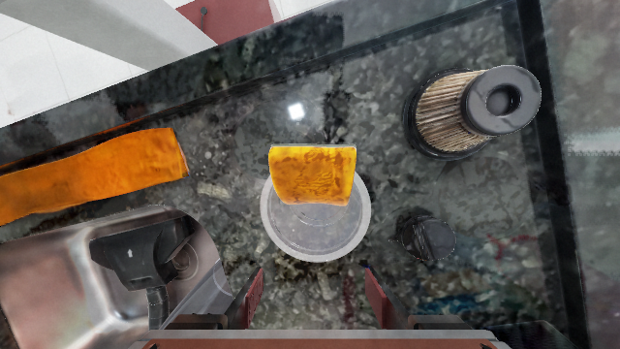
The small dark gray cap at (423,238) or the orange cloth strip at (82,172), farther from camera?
The orange cloth strip

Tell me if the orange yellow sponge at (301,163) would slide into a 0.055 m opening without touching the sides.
No

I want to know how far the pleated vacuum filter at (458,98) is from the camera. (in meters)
About 0.17 m

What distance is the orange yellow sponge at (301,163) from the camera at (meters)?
About 0.18 m

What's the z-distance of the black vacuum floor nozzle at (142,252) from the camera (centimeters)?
About 44 cm

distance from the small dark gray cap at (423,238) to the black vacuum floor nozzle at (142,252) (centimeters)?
About 53 cm

